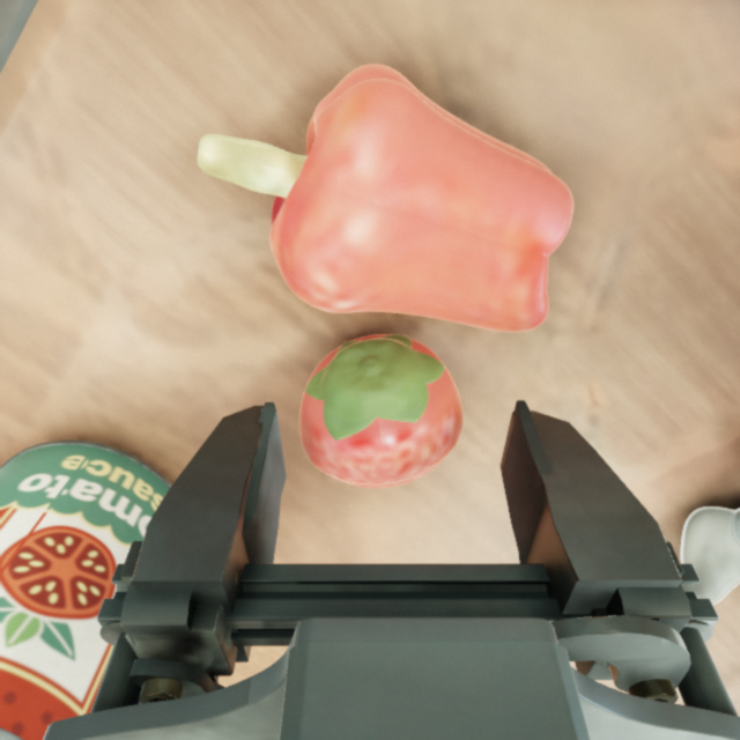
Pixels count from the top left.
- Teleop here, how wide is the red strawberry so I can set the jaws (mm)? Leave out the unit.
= 38
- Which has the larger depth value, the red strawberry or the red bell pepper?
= red strawberry
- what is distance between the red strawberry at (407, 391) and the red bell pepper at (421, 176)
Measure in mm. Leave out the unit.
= 48
